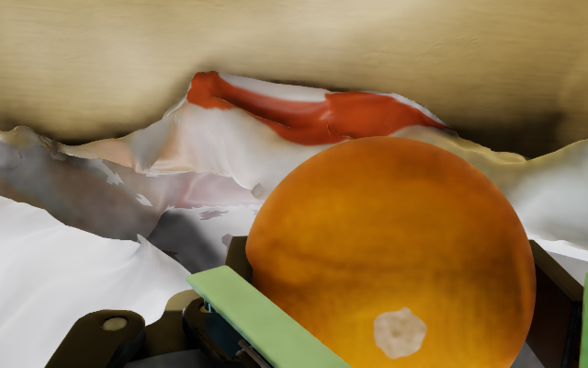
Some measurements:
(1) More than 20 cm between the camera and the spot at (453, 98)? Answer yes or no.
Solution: Yes.
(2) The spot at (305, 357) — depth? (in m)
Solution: Looks like 0.088 m.
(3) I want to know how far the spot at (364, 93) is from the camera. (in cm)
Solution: 29.3 cm, roughly.
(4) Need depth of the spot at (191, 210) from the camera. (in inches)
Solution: Estimated at 13.5 in.
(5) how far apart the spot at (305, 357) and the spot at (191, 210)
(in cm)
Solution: Roughly 26.3 cm in a straight line.
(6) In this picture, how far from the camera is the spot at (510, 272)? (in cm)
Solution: Estimated at 12.6 cm.
